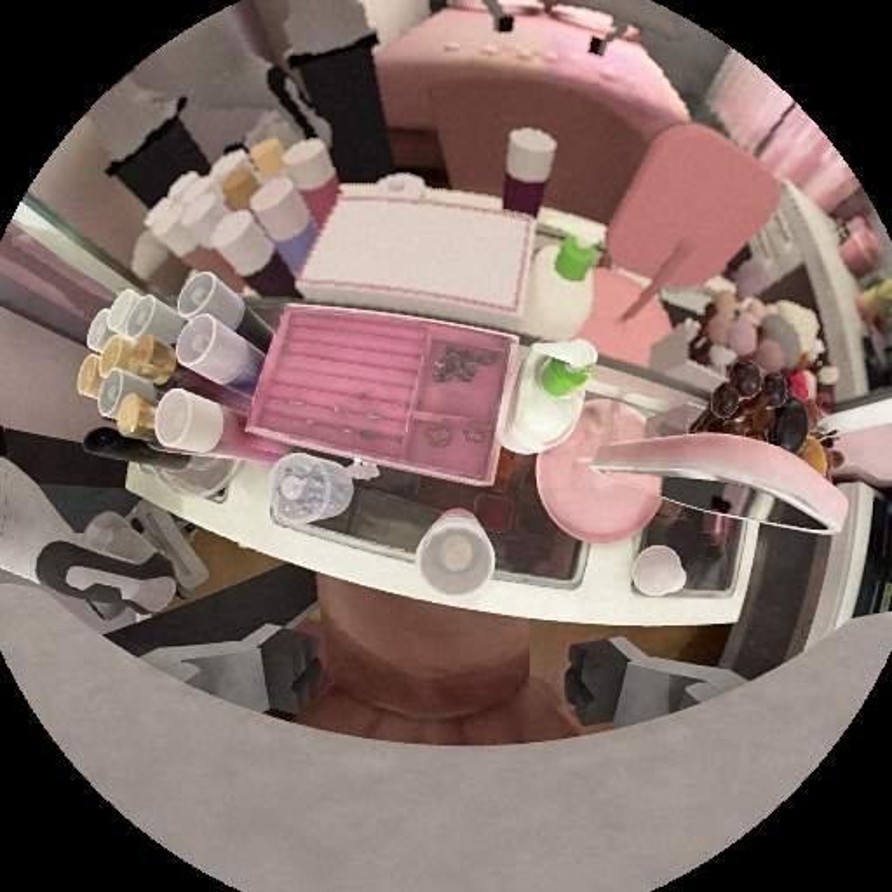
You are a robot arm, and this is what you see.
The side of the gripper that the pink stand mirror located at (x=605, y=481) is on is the right.
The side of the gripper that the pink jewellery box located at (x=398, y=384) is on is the left.
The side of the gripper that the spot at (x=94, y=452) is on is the left.
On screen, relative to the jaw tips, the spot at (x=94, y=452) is higher.
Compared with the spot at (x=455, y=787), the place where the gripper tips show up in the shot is higher.
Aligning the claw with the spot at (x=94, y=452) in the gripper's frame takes 14.9 in left and 2.8 in up.
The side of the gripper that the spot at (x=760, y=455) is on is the right.
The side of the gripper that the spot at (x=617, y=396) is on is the right.
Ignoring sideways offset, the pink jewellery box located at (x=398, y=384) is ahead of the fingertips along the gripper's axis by 7.7 in.
